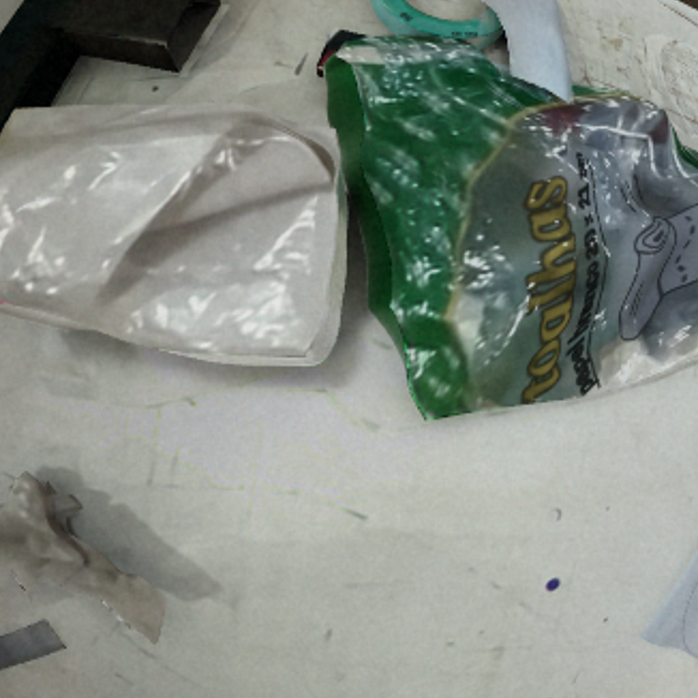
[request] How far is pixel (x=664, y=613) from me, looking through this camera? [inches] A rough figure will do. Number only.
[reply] 10
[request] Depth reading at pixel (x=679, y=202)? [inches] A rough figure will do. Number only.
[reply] 9
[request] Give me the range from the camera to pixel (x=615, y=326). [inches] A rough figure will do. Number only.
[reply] 10
